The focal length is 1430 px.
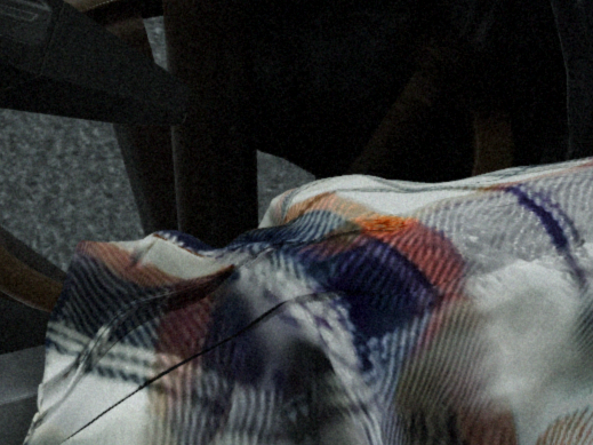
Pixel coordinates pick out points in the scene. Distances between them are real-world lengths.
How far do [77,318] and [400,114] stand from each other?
17.00 inches

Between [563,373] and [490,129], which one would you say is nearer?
[563,373]

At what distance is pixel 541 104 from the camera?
0.686m

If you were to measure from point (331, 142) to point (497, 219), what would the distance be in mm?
433

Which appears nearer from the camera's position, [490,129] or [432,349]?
[432,349]

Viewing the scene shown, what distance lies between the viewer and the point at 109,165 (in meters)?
1.529

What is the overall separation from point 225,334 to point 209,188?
13.82 inches

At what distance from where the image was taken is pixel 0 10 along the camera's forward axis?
31.3 cm

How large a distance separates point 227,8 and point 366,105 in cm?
16.8

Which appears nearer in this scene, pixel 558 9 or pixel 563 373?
pixel 563 373

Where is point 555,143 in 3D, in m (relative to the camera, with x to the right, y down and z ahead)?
(0.125, -0.038, 0.687)

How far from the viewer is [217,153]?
0.665 metres

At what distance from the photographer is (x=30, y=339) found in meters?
0.379

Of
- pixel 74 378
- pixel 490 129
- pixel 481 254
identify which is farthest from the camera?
pixel 490 129

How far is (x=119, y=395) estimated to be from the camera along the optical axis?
1.065ft

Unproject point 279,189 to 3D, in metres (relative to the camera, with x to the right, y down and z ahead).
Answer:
(-0.018, -0.035, 1.501)

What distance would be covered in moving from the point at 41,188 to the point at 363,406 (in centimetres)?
120.5

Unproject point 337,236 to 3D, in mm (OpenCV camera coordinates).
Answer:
(10, 3, 351)

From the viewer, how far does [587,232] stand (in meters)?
0.353

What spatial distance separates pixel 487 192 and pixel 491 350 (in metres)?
0.044

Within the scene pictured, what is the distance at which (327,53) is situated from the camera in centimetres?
75.4

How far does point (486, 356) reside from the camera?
347mm

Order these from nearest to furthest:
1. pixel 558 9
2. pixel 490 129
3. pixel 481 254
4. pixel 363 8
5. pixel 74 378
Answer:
pixel 74 378 < pixel 481 254 < pixel 558 9 < pixel 490 129 < pixel 363 8
